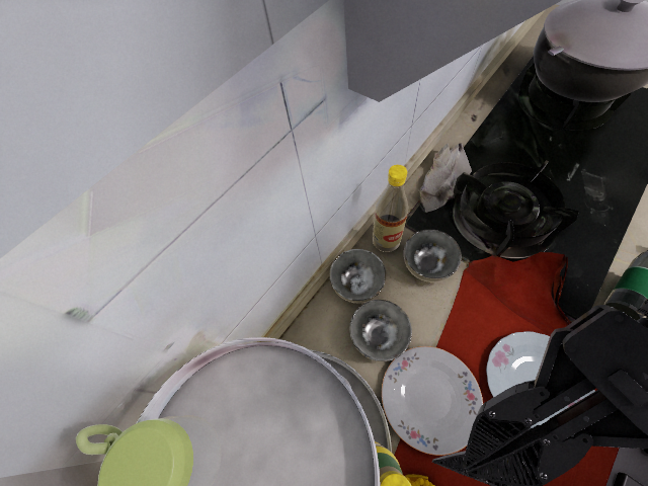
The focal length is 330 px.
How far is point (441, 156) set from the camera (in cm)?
77.7

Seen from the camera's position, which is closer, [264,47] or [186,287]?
[264,47]

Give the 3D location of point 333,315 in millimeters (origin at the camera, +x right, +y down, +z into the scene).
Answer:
(20, 148, 675)

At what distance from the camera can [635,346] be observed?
21.2 cm

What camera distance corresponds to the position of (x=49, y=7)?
0.161 m

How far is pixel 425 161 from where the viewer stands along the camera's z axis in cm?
84.3

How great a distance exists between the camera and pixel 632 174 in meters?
0.765

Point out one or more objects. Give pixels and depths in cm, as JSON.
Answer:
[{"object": "red cloth", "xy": [499, 296], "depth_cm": 65.9}, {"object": "clear vinegar bottle", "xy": [391, 209], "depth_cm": 59.3}, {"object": "steel bowl", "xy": [430, 254], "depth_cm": 71.3}, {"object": "dark pot", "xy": [572, 77], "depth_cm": 72.9}, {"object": "black pan support", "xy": [558, 209], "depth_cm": 66.3}]

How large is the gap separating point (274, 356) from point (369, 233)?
440mm

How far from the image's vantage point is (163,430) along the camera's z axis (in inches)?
10.87

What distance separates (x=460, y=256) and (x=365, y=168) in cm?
26.0

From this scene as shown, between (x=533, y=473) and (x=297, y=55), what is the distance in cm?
40.4

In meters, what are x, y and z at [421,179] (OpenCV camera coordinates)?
(0.242, -0.157, 0.817)

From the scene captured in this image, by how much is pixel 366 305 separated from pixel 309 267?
130 mm

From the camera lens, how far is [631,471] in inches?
36.37

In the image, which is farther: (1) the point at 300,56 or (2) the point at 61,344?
(1) the point at 300,56

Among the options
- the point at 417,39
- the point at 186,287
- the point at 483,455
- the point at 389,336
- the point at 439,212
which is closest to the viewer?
the point at 483,455

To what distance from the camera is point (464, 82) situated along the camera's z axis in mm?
830
